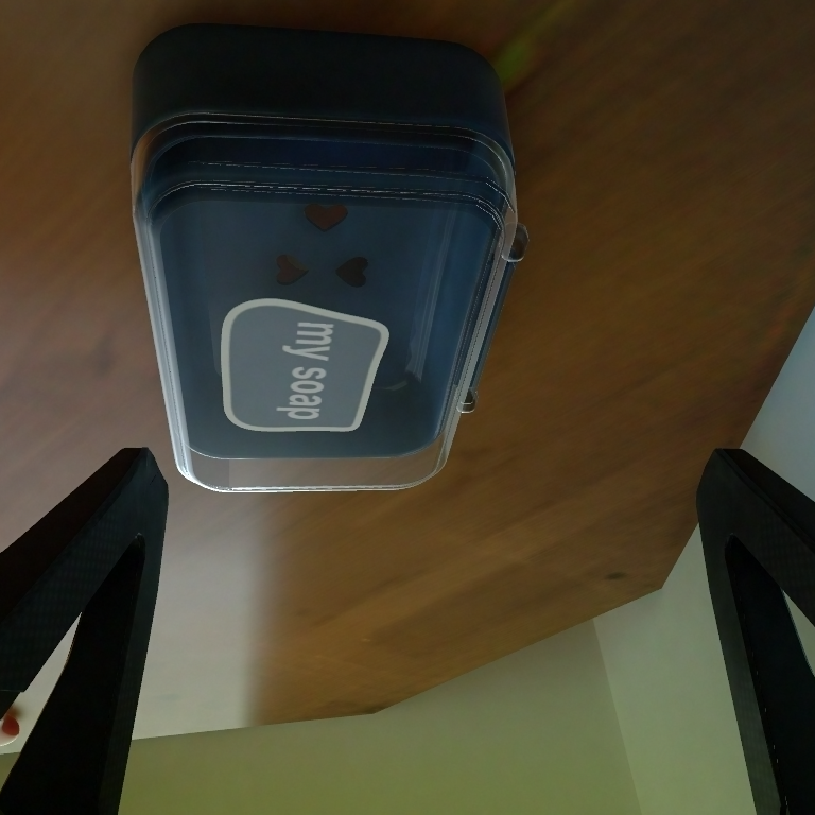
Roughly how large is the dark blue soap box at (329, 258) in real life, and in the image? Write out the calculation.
Actual span ≈ 12.4 cm
Edge pixels: (326, 30), (334, 490)
Span in the image = √((334 − 326)² + (490 − 30)²) = 460 px
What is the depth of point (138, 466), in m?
0.126
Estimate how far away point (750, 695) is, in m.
0.121
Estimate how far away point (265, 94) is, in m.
0.164
